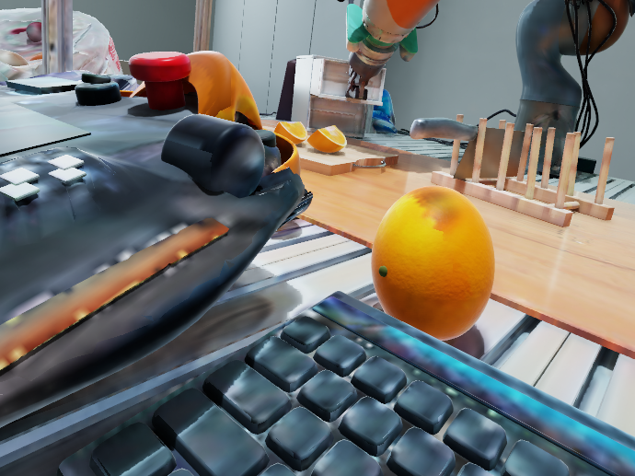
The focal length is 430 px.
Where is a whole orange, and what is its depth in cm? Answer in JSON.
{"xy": [441, 246], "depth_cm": 20.8}
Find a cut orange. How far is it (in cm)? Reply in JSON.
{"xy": [317, 140], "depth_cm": 68.2}
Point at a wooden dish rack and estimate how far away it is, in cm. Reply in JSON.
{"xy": [571, 203], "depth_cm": 59.5}
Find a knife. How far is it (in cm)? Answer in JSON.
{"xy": [464, 171], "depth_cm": 63.5}
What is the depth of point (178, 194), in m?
0.15
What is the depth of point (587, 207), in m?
0.60
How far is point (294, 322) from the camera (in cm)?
18.8
